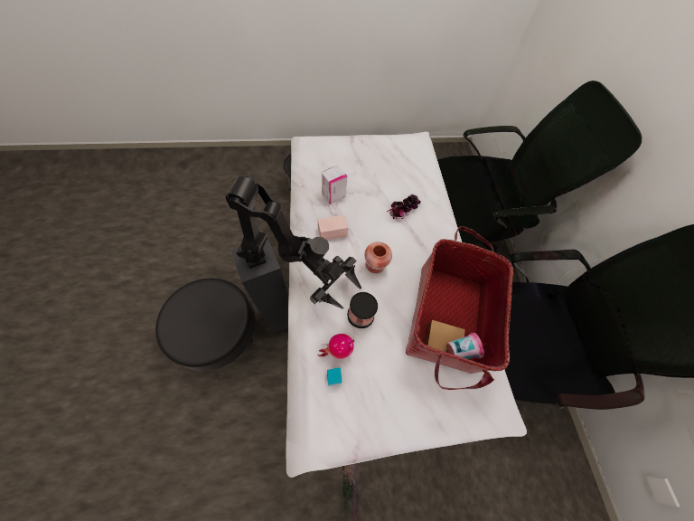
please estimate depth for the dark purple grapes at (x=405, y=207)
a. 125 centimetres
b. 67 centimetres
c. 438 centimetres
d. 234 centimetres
a
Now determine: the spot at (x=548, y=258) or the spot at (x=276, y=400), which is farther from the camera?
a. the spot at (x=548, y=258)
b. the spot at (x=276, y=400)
b
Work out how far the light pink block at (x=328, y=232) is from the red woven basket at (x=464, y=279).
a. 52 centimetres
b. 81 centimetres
a
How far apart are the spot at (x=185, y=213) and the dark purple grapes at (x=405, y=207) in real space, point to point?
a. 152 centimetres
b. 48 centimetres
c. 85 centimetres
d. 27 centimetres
a
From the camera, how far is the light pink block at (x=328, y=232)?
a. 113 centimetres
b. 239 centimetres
a
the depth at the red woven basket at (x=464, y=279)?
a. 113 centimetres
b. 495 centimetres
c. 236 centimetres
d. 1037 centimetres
a
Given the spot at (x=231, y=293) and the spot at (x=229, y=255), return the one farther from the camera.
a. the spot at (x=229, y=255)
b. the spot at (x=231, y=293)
a
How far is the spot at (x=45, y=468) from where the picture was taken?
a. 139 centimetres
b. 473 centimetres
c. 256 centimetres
a
